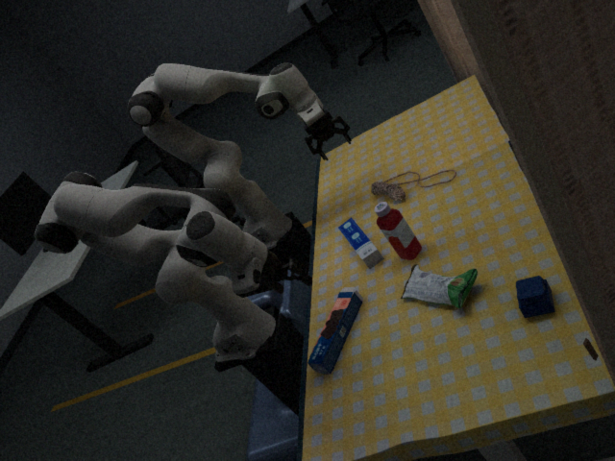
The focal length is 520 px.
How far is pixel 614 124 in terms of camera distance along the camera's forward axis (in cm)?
63.6

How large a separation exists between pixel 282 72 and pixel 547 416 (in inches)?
44.01

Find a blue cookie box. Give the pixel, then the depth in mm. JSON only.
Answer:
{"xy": [329, 345], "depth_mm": 1352}

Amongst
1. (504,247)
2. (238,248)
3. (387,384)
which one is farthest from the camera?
(504,247)

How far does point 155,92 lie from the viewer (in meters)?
1.610

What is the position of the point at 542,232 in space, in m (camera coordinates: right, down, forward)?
(0.577, 0.006, 1.283)

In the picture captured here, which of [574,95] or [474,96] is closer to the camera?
[574,95]

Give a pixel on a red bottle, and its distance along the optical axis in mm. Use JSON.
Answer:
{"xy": [403, 234], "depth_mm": 1432}

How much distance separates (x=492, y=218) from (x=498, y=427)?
590mm

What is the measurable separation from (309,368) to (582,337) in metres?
0.672

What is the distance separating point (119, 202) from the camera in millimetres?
1204

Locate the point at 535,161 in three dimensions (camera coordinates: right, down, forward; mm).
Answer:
(265, -80, 607)

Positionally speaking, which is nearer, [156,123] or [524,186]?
[524,186]

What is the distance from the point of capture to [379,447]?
111.7 centimetres

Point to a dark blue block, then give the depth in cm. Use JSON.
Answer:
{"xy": [530, 293], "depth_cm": 110.5}

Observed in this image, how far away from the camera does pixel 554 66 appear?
57.0 centimetres

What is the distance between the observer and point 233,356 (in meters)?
1.586

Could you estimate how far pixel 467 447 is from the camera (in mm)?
1069

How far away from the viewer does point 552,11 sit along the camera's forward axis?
1.773ft

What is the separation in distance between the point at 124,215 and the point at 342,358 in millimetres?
651
